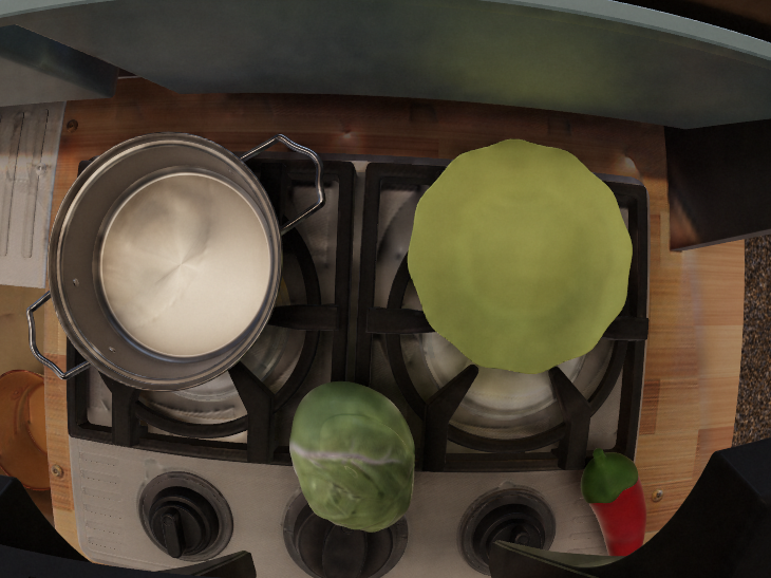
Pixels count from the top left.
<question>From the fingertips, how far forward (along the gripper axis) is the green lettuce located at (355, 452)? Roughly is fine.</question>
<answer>approximately 4 cm</answer>
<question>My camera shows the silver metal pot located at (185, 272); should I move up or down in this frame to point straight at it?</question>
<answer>up</answer>
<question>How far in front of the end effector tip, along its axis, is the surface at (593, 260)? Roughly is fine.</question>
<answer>approximately 9 cm</answer>
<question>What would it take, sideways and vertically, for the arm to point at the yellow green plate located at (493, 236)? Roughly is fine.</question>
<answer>right 5 cm, then up 7 cm</answer>
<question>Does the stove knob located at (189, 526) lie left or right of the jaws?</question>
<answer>left</answer>
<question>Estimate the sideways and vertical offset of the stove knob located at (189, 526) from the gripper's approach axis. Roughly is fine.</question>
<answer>left 8 cm, then down 5 cm</answer>
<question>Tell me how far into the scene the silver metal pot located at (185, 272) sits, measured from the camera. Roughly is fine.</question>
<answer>approximately 22 cm</answer>
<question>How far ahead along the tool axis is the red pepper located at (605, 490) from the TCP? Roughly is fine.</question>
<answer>approximately 5 cm</answer>
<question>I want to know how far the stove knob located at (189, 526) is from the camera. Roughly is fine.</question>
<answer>approximately 21 cm</answer>
